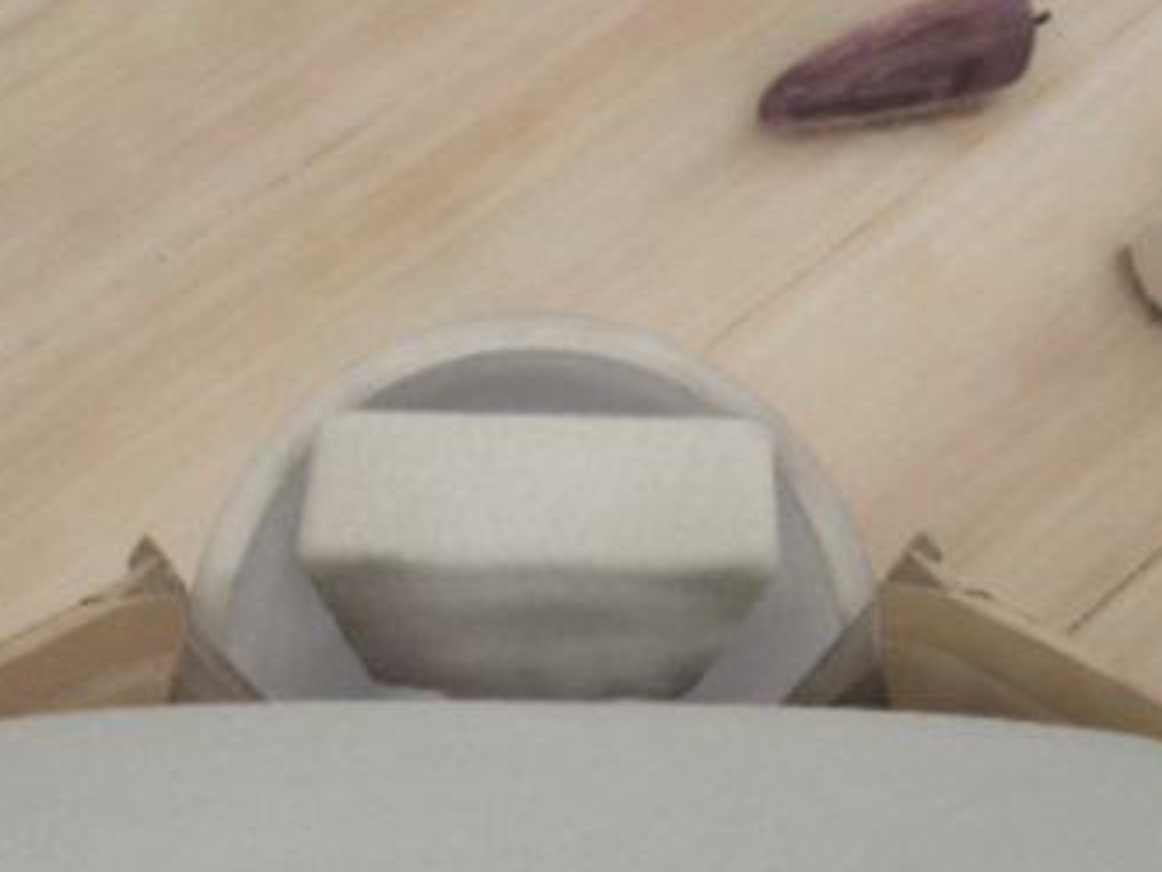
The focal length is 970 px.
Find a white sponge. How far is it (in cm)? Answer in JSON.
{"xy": [533, 541], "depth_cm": 13.8}
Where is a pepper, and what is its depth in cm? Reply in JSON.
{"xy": [967, 57], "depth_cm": 35.9}
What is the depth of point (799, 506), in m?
0.154
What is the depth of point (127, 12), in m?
0.399
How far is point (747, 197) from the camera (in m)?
0.381
